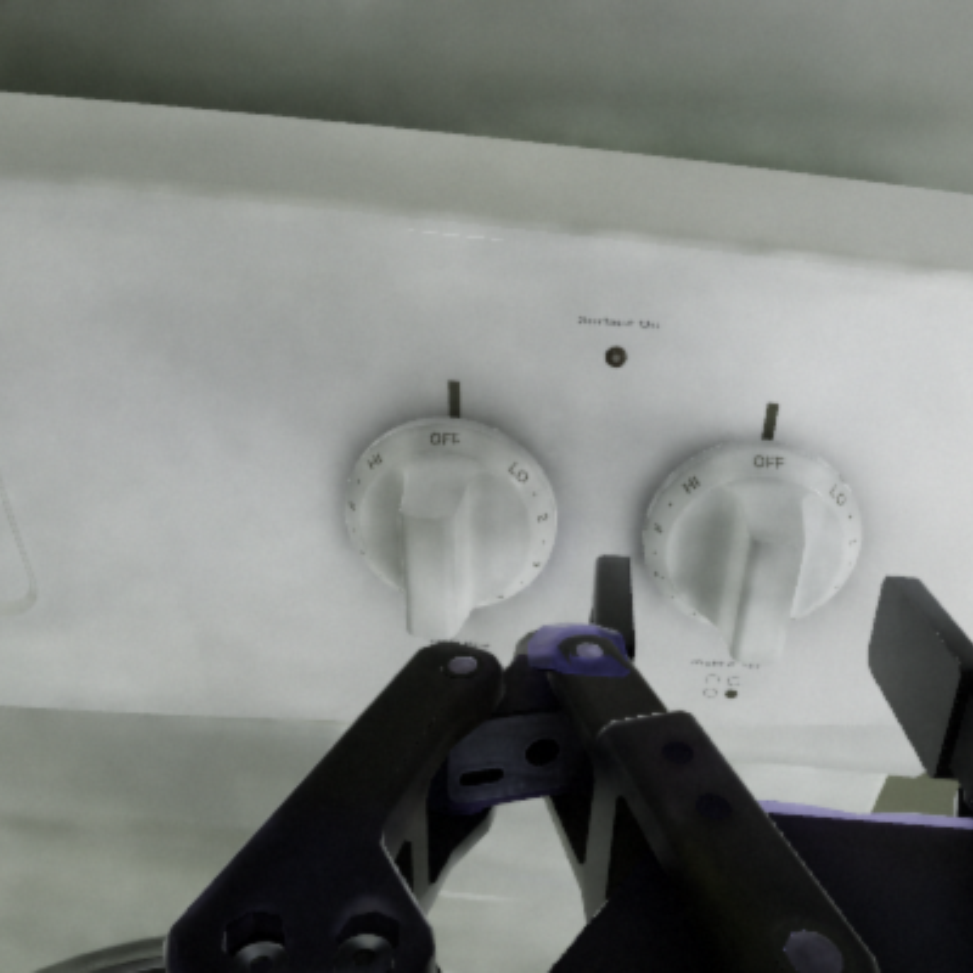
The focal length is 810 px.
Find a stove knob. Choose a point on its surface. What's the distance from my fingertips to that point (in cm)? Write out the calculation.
Where the fingertips would meet: pixel (747, 598), depth ≈ 17.1 cm
Stove knob: pixel (443, 514), depth ≈ 16.9 cm
Forward = object depth − fingertip depth = 16.9 − 17.1 = -0.2 cm
Right of the fingertips ≈ -6.4 cm
Down from the fingertips ≈ -1.8 cm
Total distance = √(forward² + right² + down²) = √((-0.2)² + (-6.4)² + (-1.8)²) = 6.7 cm
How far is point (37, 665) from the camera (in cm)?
23.9
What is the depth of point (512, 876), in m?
0.327
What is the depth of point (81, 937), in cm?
32.2
